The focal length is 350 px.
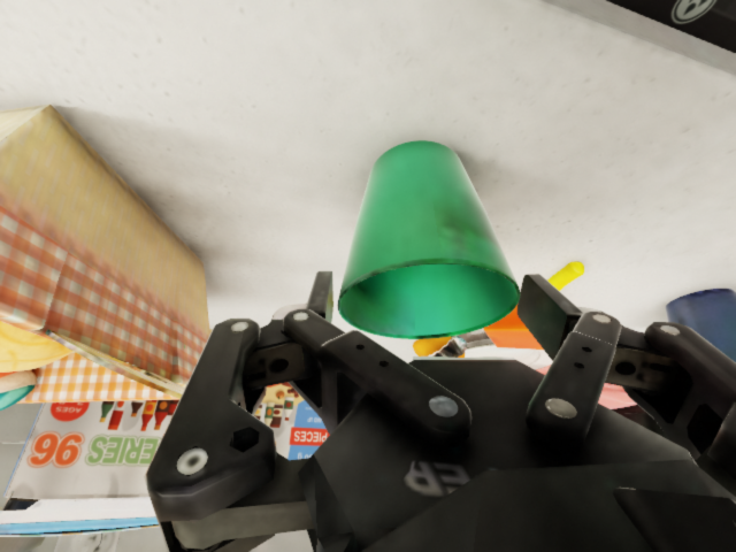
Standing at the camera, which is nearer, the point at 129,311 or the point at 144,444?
the point at 129,311

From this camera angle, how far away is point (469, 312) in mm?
185

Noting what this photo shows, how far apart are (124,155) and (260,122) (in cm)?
7.9

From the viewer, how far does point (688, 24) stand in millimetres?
188

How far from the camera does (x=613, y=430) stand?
0.259 ft

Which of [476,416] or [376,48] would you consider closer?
[476,416]

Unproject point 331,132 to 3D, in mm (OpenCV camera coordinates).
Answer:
(-18, -70, 173)

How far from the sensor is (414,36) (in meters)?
0.14

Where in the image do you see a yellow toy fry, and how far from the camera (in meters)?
(566,275), 0.281 meters

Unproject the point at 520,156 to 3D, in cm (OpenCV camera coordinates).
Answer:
(8.0, -6.2, 18.6)

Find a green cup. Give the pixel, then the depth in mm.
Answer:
[452,285], 196 mm

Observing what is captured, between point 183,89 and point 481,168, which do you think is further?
point 481,168

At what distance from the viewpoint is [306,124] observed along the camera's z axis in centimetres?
16.9

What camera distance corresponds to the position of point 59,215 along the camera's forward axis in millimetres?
149

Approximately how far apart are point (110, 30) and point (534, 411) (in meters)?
0.19

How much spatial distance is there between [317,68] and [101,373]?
0.25 metres

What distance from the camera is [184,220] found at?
0.23 m

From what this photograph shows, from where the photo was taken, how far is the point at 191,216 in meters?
0.23

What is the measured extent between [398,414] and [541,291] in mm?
95
